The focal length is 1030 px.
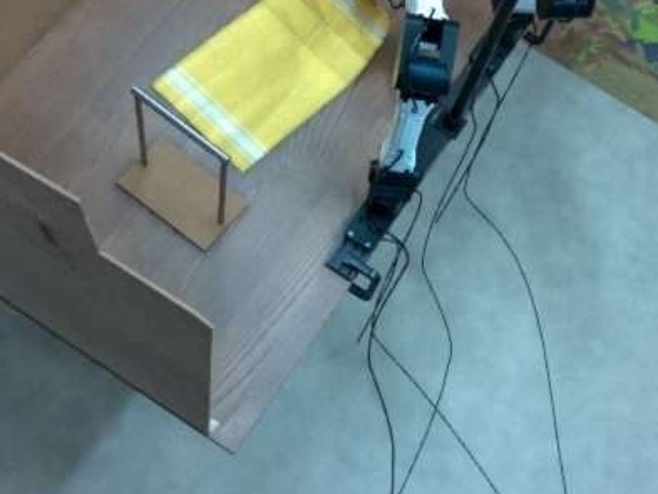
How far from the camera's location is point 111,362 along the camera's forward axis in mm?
1813

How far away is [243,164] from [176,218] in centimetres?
17.7

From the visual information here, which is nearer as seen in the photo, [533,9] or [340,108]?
[533,9]

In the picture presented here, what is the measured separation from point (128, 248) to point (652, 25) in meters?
1.610

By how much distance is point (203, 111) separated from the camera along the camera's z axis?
2090 millimetres

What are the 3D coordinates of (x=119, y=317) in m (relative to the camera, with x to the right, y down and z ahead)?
(-0.296, 0.100, 1.477)

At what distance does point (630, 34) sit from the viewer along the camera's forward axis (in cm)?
284.2

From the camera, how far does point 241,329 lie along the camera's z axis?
6.357 feet

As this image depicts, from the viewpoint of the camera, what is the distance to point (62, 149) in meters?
2.028

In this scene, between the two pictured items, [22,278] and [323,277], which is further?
[323,277]

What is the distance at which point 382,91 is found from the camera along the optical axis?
7.092ft

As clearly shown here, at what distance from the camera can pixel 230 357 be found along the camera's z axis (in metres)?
1.915

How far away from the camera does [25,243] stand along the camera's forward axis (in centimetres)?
142.1

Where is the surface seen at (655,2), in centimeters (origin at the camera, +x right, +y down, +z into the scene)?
(86.4, -64.7, 269.6)

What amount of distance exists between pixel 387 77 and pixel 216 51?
0.360 metres

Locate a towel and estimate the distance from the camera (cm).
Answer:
[318, 49], 216.6 cm

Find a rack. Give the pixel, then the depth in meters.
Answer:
(200, 196), 2.012 meters

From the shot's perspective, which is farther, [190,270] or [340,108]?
[340,108]

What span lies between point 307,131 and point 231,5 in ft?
1.085
